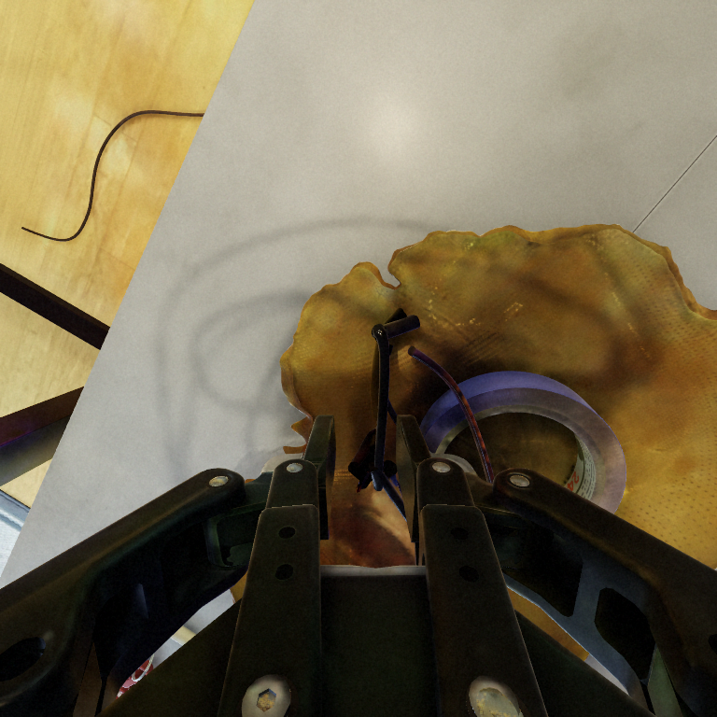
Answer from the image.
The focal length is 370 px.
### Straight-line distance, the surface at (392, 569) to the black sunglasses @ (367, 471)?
9 cm

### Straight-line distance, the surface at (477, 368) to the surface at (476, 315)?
3 cm

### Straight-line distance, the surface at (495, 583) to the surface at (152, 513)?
7 cm

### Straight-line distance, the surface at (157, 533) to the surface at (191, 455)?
20 cm

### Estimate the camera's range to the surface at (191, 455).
26 cm

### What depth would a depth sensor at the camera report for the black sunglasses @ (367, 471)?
16 cm

